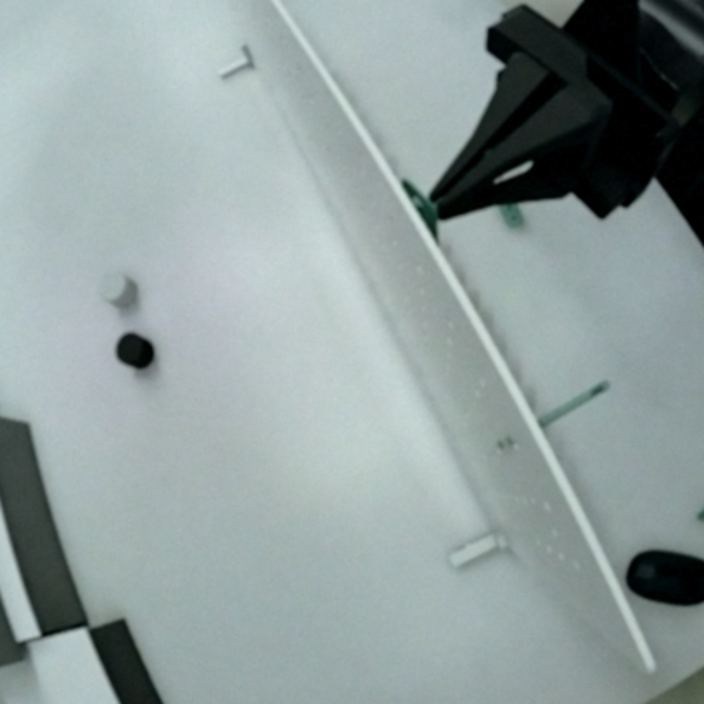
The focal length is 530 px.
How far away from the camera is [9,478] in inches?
20.48

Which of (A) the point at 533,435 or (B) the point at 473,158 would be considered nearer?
(A) the point at 533,435

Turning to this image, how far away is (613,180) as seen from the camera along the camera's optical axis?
0.225 meters

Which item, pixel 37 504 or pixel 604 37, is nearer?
pixel 604 37

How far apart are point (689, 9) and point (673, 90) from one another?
0.223 ft

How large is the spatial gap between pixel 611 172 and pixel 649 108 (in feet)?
0.153

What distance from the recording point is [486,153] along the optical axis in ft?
0.682

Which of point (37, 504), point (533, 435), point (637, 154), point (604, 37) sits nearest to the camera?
point (533, 435)

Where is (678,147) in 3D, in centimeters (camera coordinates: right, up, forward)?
(60.2, 35.9, 78.7)

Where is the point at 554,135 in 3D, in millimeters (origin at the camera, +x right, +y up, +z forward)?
(83, 86, 191)

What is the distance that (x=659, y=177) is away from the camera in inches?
35.14

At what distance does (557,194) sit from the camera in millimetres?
239

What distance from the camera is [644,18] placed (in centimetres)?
19.0

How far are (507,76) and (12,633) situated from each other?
2.161ft

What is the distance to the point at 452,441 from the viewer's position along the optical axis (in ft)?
1.645

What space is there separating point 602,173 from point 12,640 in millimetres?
666

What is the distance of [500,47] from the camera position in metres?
0.210

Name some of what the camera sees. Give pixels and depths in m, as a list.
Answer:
- black computer mouse [697,587]: 0.405 m
- white perforated mounting plate [544,505]: 0.183 m
